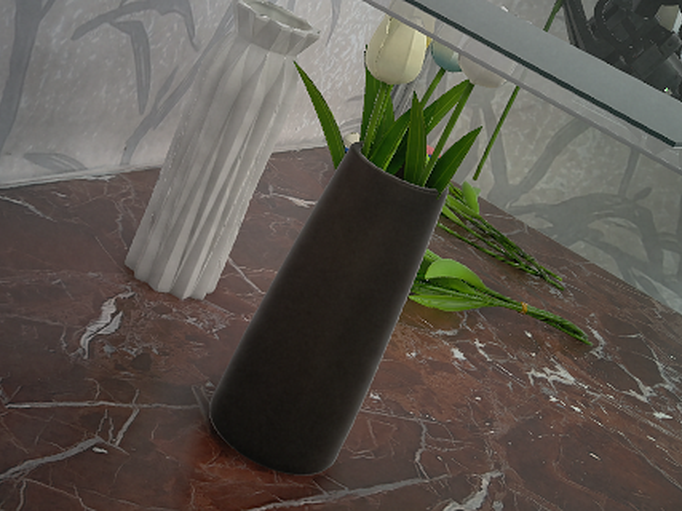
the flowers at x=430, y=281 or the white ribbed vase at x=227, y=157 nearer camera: The white ribbed vase
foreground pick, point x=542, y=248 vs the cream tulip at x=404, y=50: The cream tulip at x=404, y=50
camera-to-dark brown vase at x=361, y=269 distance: 68.4 cm
